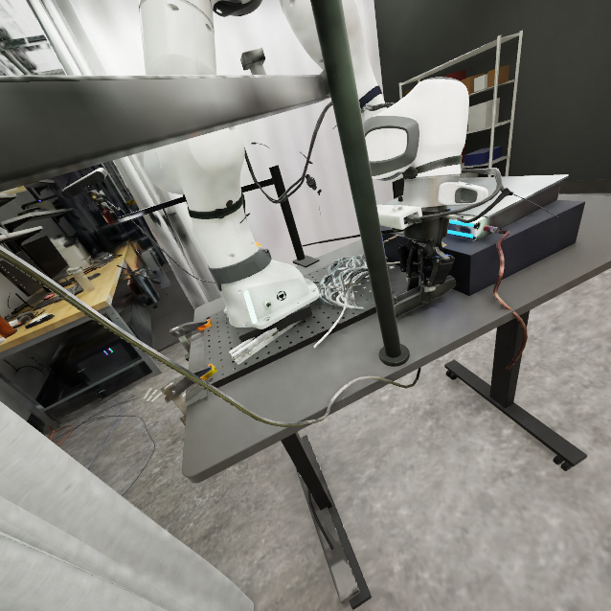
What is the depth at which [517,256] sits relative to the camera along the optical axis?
54.4cm

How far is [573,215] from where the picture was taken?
0.552 meters

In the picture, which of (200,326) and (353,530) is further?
(353,530)

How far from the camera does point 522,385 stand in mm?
1368

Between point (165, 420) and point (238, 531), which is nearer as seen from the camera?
point (238, 531)

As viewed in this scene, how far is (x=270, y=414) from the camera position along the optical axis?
0.437 m

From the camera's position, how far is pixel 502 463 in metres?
1.104

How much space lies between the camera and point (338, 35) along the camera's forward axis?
0.242 meters

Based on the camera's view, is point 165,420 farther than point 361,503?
Yes

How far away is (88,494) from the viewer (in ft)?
1.715

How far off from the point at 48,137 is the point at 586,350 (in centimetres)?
212.5

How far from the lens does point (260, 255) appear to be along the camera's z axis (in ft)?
1.819

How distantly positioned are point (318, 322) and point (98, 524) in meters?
0.609

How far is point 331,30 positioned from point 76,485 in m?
0.803

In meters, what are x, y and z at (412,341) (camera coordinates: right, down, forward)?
(0.195, 0.067, 0.483)

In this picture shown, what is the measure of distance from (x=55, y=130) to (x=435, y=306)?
22.95 inches

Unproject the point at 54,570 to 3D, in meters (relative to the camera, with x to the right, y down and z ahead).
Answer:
(-0.338, 0.356, 0.352)
